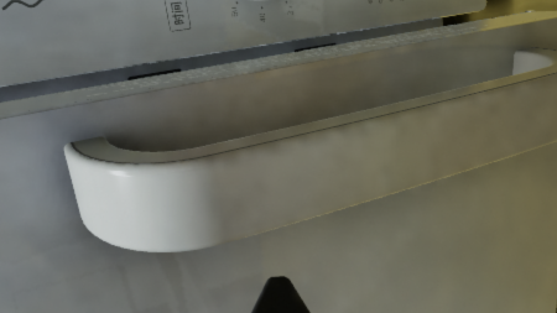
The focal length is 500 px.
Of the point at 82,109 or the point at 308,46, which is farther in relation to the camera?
the point at 308,46

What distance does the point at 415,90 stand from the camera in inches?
6.81

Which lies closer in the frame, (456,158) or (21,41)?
(456,158)

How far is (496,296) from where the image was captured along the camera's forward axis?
0.741 feet

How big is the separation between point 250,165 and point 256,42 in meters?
0.100

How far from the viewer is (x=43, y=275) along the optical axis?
13.5cm

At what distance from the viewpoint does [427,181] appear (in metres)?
0.136

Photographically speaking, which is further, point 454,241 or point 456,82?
point 454,241

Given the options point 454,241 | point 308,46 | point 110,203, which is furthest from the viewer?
point 308,46

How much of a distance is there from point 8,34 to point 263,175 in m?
0.108

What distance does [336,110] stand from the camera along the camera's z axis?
0.161 m

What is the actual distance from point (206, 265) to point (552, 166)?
156mm

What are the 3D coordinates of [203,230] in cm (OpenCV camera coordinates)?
(-1.7, 1.7, 11.2)

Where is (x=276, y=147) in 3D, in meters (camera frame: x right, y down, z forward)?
(0.000, -0.002, 0.113)

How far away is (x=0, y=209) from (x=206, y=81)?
0.063m

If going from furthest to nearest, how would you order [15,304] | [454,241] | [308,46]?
[308,46] → [454,241] → [15,304]

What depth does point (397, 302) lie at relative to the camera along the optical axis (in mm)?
199

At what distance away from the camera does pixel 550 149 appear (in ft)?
0.699

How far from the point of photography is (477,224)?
206 millimetres

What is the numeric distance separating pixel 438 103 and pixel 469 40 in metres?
0.058

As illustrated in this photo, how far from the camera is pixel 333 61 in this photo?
0.156 m

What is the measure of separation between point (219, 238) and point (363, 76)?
0.077 metres

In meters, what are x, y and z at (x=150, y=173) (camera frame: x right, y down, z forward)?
(-0.027, 0.004, 0.106)
